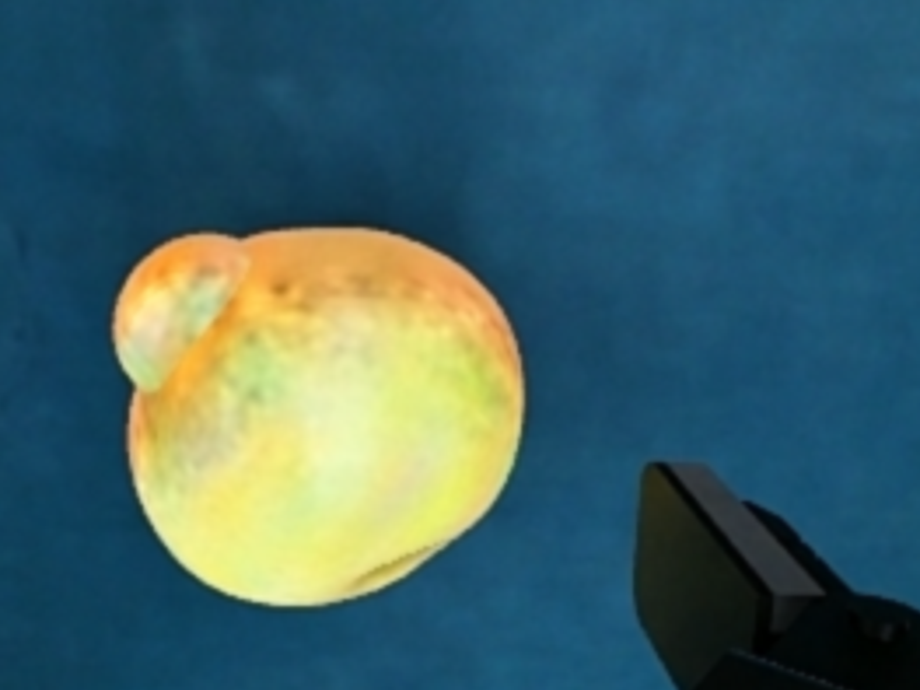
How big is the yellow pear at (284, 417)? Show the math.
Physical size: about 7.0 cm
Endpoints: (130, 427), (523, 403)
Apparent size = sqrt((523 - 130)^2 + (427 - 403)^2) = 394 px
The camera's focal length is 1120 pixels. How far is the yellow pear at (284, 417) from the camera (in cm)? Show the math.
Depth = focal length * physical size / apparent size = 1120 * 7.0 / 394 = 19.9 cm
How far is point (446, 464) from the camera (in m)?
0.187
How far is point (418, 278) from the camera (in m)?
0.196
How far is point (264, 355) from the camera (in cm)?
18.4
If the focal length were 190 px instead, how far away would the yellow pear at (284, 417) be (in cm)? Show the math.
Depth = focal length * physical size / apparent size = 190 * 7.0 / 394 = 3.4 cm
